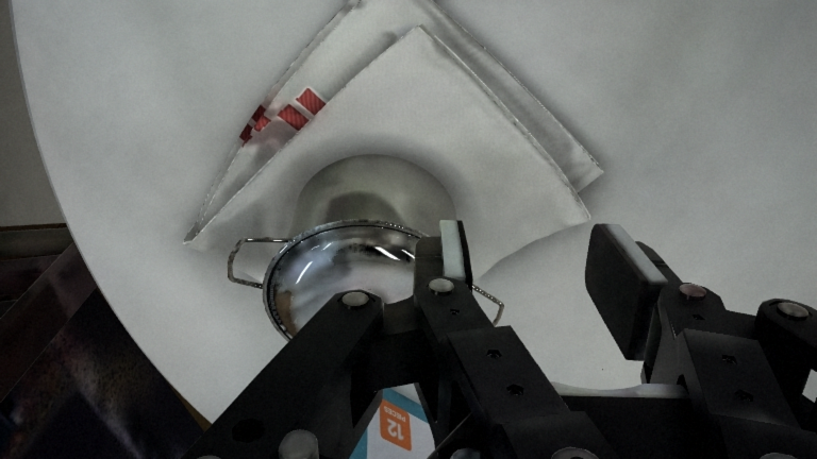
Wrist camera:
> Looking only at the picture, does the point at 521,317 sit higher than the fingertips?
No.
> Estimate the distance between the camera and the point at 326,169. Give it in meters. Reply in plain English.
In this image, the depth of the point at 326,169 is roughly 0.289 metres.
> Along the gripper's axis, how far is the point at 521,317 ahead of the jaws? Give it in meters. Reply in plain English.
The point at 521,317 lies ahead of the gripper tips, along the gripper axis, by 0.172 metres.
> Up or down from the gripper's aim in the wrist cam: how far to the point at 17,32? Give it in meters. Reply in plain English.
The TCP, moving up or down in the tool frame to center on the point at 17,32, needs to go 0.048 metres up.
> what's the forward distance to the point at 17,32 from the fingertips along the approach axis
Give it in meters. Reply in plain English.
The forward distance from the fingertips along the gripper's axis to the point at 17,32 is 0.130 metres.
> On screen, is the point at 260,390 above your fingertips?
No.
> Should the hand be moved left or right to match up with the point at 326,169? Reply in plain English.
To center on the point at 326,169, the arm must translate left.
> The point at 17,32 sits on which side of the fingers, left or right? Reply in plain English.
The side of the gripper that the point at 17,32 is on is the left.
